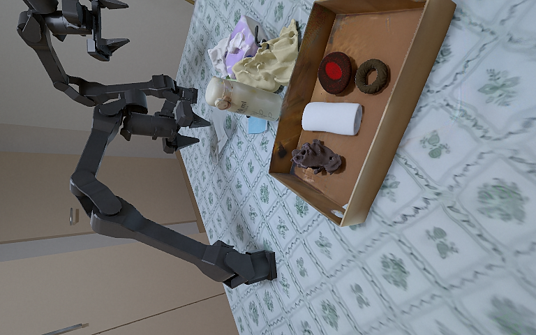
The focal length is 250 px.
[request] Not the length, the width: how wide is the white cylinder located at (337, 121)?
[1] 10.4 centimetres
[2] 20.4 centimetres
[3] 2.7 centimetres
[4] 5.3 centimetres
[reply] 4
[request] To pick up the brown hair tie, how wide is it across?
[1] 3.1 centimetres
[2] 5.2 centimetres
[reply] 2
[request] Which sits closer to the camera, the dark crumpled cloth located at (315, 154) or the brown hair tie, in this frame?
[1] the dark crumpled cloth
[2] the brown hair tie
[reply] 2
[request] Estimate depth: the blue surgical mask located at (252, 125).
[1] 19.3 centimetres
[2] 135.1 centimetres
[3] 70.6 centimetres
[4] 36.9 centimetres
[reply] 3
